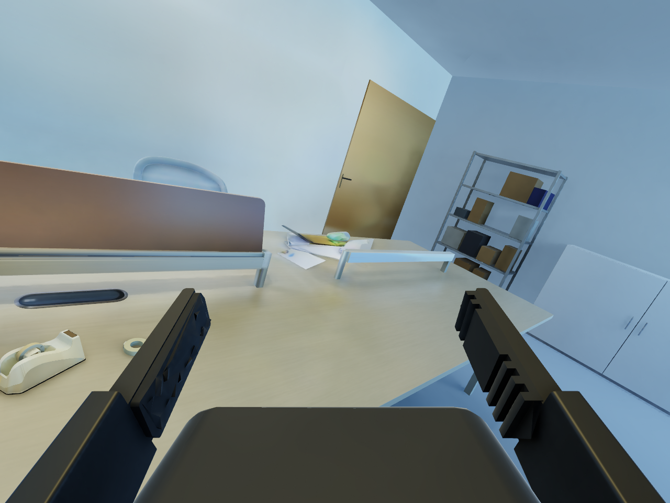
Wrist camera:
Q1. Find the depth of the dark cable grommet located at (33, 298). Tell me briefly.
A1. About 72 cm from the camera.

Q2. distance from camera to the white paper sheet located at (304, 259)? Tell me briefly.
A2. Close to 149 cm.

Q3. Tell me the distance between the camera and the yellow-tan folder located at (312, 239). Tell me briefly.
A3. Roughly 176 cm.

